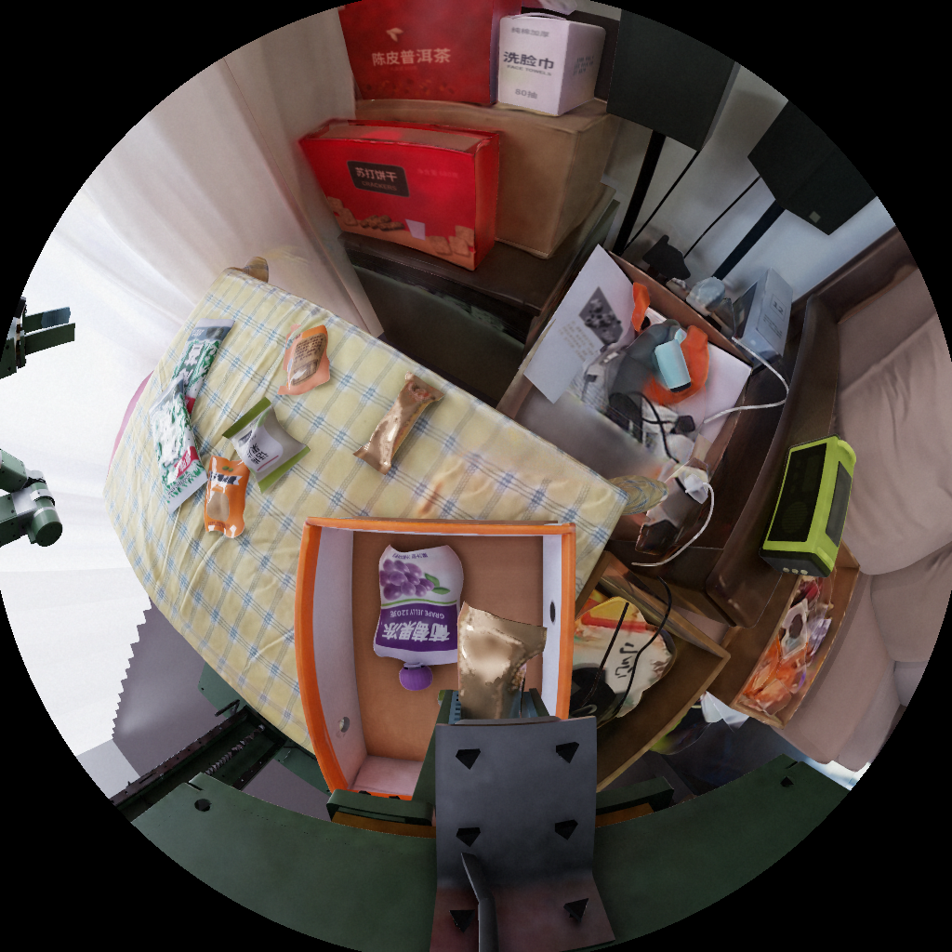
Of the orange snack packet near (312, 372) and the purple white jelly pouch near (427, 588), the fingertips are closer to the purple white jelly pouch.
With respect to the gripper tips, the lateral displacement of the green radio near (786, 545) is 32.3 cm to the right.
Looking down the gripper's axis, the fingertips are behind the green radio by 11.1 cm.
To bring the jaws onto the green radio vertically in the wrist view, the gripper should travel 5.0 cm up.
